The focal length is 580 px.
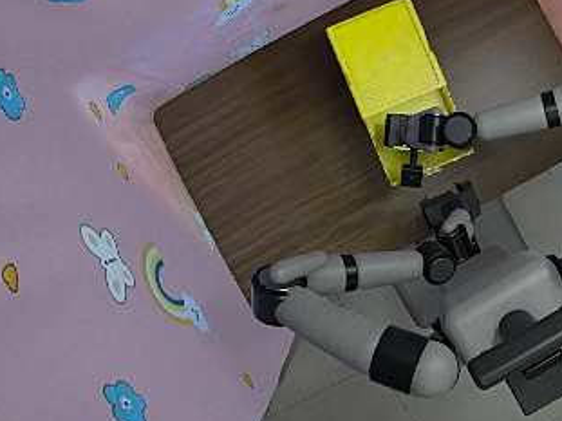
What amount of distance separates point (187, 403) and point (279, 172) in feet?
2.228

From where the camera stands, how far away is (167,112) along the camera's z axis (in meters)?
1.470

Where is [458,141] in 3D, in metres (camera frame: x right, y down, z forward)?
(0.295, -0.115, 0.938)

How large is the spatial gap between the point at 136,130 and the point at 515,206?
1.400m

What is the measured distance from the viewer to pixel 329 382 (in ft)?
7.276

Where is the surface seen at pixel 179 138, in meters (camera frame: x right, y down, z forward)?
(-0.260, -0.180, 1.469)

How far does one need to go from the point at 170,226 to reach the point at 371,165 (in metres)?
0.501

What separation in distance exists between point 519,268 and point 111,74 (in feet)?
2.764

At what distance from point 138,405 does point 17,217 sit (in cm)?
30.5

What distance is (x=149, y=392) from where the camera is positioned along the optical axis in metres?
0.828

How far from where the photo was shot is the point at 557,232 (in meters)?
2.015

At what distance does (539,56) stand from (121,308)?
1.102 meters

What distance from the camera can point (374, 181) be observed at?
1391 millimetres

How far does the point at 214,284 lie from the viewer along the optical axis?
1.294 meters

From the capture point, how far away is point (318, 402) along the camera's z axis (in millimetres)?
2233

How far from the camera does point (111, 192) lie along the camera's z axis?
1041 millimetres

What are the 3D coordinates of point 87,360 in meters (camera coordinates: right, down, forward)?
(-0.265, 0.200, 0.747)

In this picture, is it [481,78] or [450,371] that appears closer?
[450,371]

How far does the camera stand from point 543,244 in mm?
2029
